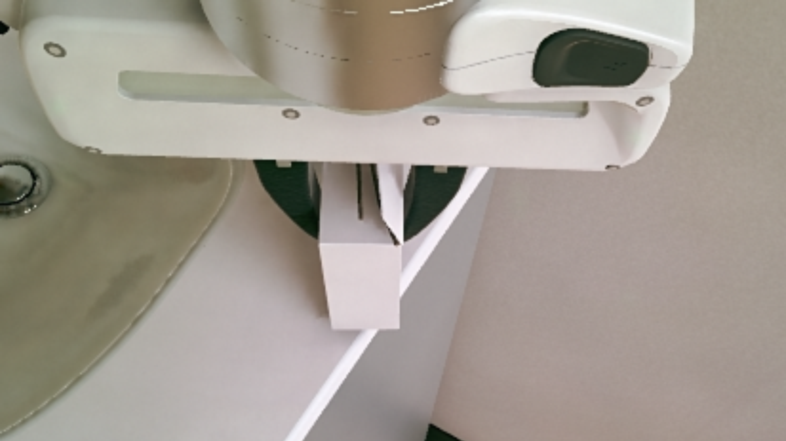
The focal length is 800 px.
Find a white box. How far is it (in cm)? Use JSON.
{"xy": [349, 274], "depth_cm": 35.3}
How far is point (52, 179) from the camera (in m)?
0.582
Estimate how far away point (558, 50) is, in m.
0.195
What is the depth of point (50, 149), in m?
0.584
